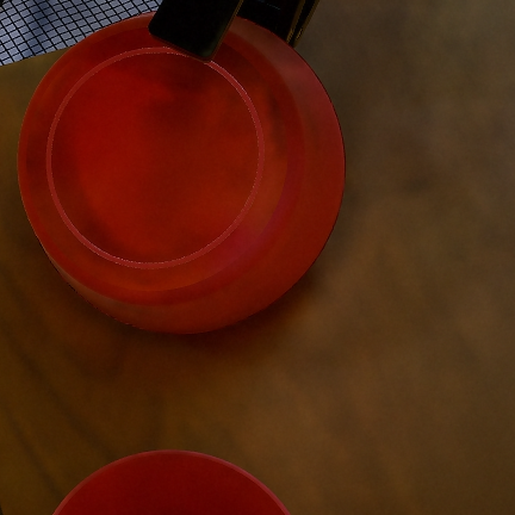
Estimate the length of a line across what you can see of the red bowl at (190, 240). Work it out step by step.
Physical span ≈ 11.4 cm
Edges: (38, 241), (328, 96)
Span in pixels = √((328 − 38)² + (241 − 96)²) = 324 px
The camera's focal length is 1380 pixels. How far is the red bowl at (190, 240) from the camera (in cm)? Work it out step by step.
Distance = focal length × physical span ÷ span in pixels = 1380 × 11.4 ÷ 324 = 48.6 cm
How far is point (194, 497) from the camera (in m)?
0.424
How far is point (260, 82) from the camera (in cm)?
45.3
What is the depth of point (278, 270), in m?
0.473
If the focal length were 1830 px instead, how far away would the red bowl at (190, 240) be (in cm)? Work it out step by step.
Distance = focal length × physical span ÷ span in pixels = 1830 × 11.4 ÷ 324 = 64.4 cm
